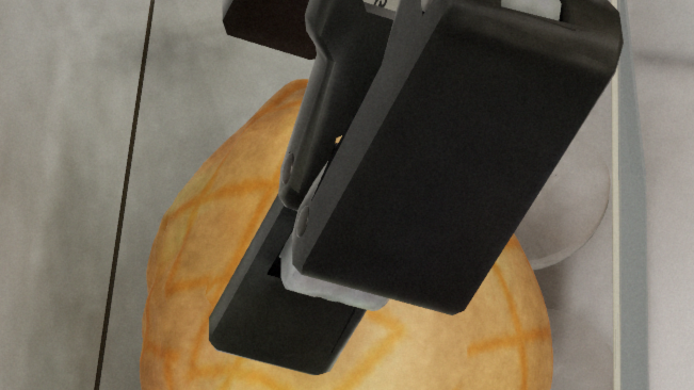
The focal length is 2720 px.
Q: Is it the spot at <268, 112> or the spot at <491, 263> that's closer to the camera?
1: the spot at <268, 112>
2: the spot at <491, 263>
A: 2: the spot at <491, 263>
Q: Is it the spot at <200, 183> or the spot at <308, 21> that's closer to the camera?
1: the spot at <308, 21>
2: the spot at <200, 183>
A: 1: the spot at <308, 21>
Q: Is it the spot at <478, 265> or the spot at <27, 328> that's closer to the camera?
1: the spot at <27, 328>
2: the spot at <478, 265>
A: 2: the spot at <478, 265>
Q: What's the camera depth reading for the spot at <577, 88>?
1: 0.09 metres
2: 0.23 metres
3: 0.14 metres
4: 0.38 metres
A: 4: 0.38 metres
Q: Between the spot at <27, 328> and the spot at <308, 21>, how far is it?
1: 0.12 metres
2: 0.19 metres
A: 2: 0.19 metres
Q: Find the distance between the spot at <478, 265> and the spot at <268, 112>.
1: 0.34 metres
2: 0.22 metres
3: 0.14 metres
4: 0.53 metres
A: 3: 0.14 metres
